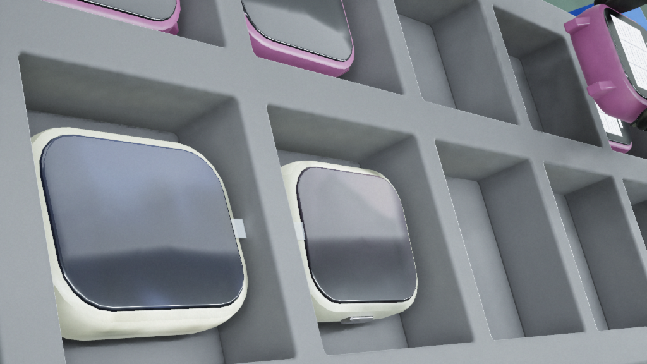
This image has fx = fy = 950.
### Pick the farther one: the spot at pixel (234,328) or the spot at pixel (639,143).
spot at pixel (639,143)

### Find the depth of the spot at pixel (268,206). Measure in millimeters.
210

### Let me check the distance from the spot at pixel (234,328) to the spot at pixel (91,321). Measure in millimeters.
44

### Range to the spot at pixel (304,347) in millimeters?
201

